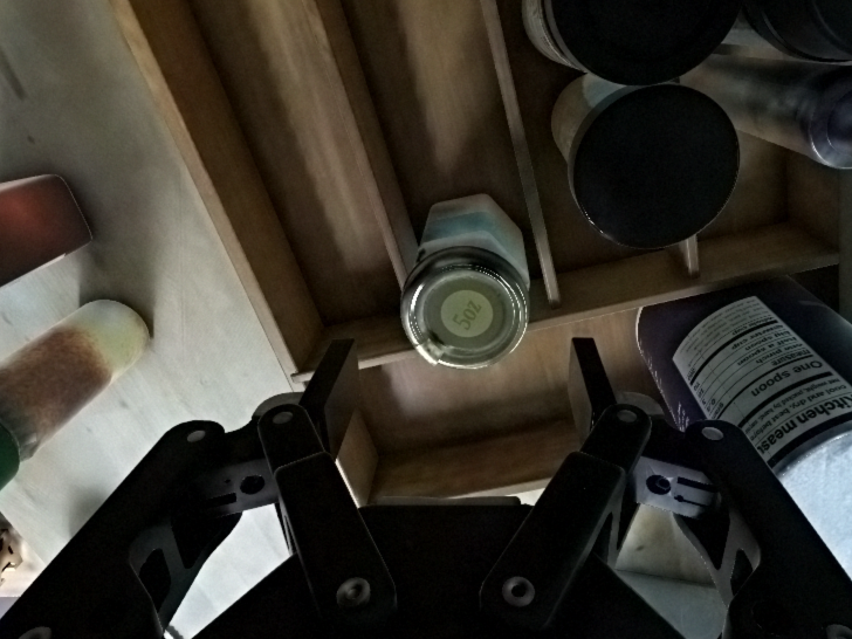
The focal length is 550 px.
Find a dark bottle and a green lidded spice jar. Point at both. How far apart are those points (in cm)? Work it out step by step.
Dark bottle: at (13, 229), depth ≈ 24.2 cm
Green lidded spice jar: at (38, 368), depth ≈ 24.4 cm
Difference in the image plane ≈ 6.2 cm
Depth difference = 24.4 - 24.2 = 0.2 cm
Straight-line distance = √(difference in the image plane² + depth difference²) = √(6.2² + 0.2²) = 6.2 cm
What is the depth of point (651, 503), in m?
0.13
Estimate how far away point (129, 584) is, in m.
0.09
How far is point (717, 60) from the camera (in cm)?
20.3
